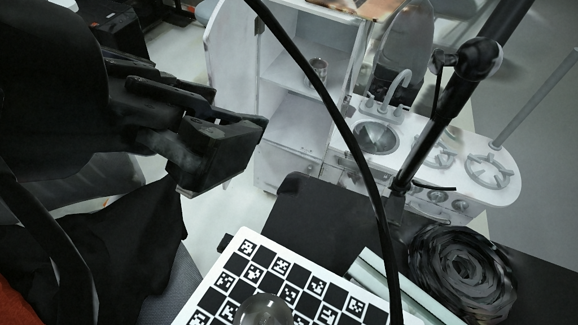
Point (496, 323) sits 0.334 metres from the camera.
Point (317, 150) sits 1.031 metres from the camera.
The distance from the camera to point (83, 237) is 0.542 metres.
The scene depth at point (196, 160) is 0.129 metres.
